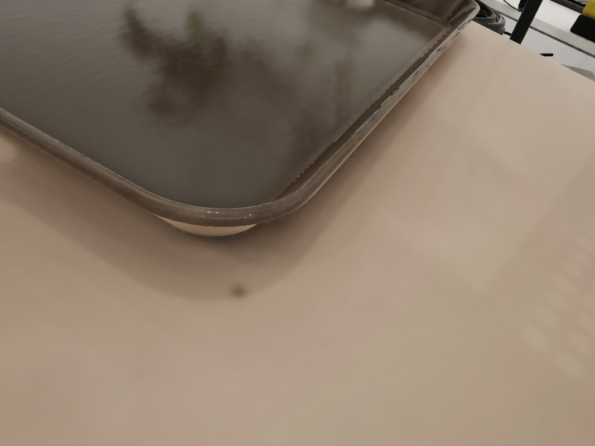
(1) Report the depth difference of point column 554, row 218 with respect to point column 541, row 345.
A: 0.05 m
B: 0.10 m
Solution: A: 0.05 m
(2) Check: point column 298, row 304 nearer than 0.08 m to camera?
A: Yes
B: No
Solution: B: No
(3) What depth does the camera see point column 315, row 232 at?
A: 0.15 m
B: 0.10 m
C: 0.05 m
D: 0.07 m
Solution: A: 0.15 m
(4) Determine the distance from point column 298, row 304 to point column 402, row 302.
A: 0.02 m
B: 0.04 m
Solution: B: 0.04 m
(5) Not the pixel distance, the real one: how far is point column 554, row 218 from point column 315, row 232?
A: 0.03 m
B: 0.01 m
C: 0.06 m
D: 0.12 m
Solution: D: 0.12 m
